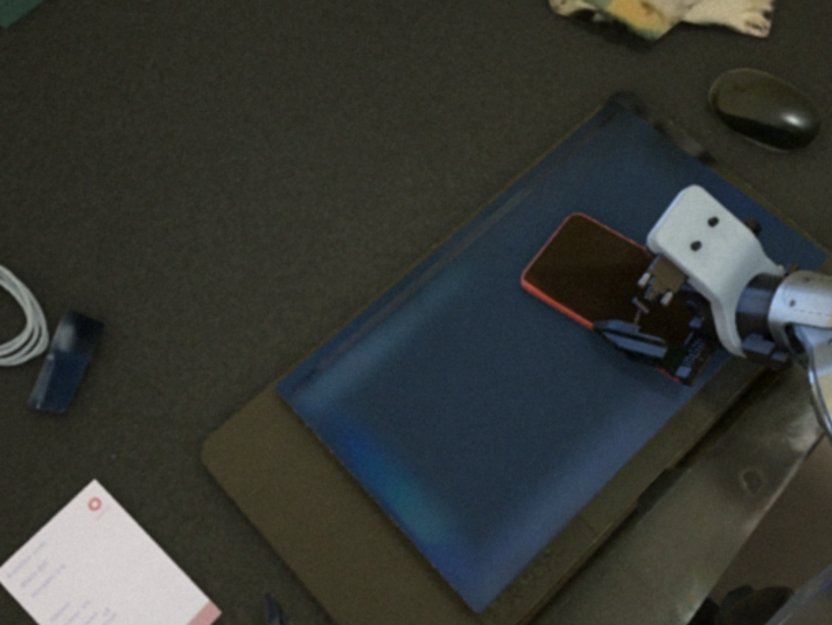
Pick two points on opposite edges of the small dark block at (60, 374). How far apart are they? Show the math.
Real size ≈ 7.4 cm
Edge pixels: (47, 410), (84, 316)
Size in pixels = √((84 − 47)² + (410 − 316)²) = 101 px
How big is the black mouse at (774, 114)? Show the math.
Real size ≈ 9.9 cm
Edge pixels: (713, 84), (816, 135)
Size in pixels = √((816 − 713)² + (135 − 84)²) = 115 px
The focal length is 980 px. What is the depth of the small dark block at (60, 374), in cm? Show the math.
Distance = focal length × real size / size in pixels = 980 × 7.4 / 101 = 71.8 cm
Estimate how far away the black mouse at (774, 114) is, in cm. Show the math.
Distance = focal length × real size / size in pixels = 980 × 9.9 / 115 = 84.4 cm
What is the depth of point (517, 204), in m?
0.774
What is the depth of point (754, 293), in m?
0.606
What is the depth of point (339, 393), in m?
0.703
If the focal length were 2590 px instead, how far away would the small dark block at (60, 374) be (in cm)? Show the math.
Distance = focal length × real size / size in pixels = 2590 × 7.4 / 101 = 189.8 cm
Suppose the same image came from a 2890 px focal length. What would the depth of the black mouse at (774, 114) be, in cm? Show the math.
Distance = focal length × real size / size in pixels = 2890 × 9.9 / 115 = 248.8 cm
